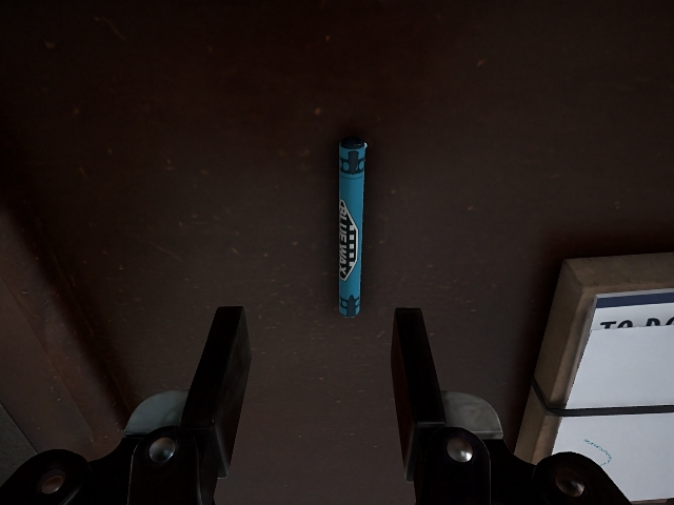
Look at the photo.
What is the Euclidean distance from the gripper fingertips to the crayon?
0.047 m

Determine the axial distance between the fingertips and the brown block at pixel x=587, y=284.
0.036 m

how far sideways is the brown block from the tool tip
0.096 m to the right

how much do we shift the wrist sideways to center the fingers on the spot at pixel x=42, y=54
0.083 m to the left

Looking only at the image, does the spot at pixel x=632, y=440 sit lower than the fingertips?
yes

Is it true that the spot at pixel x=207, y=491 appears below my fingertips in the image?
yes

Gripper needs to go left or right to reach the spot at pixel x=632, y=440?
right

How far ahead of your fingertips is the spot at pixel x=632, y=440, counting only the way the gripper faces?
0.030 m

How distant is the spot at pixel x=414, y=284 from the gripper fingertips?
0.070 m

